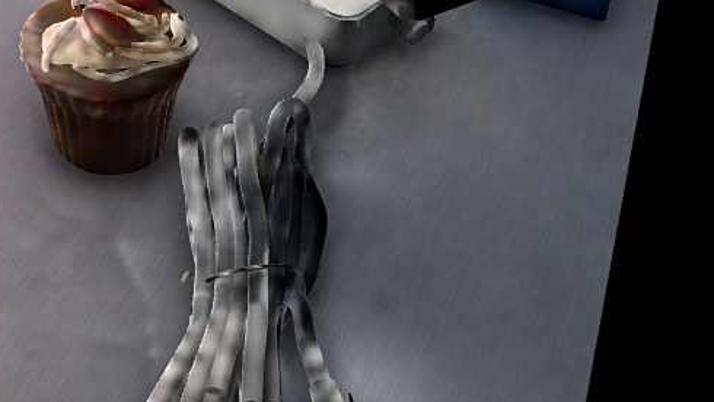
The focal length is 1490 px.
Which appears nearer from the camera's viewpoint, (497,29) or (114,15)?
(114,15)

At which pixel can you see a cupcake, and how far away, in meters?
(95, 56), 0.578 meters

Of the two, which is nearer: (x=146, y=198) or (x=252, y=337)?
(x=252, y=337)

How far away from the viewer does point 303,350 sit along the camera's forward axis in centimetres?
54.7

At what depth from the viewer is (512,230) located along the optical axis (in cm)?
61.7

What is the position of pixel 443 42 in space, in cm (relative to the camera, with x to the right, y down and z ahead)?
(4.0, -7.3, 69.2)

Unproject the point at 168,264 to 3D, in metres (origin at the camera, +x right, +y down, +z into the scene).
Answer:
(-0.073, 0.025, 0.587)

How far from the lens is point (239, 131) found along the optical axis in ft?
1.89

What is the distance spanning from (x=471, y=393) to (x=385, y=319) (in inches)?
1.82

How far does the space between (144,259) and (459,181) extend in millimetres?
137

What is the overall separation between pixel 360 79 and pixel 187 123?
0.267 ft

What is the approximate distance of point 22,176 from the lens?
2.000 feet

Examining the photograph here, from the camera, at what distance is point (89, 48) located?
1.900ft

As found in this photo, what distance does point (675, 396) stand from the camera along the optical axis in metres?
1.21

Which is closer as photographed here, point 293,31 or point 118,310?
point 118,310

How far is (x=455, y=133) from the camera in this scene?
652 millimetres

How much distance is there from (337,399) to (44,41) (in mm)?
180

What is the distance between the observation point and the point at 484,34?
2.293 ft
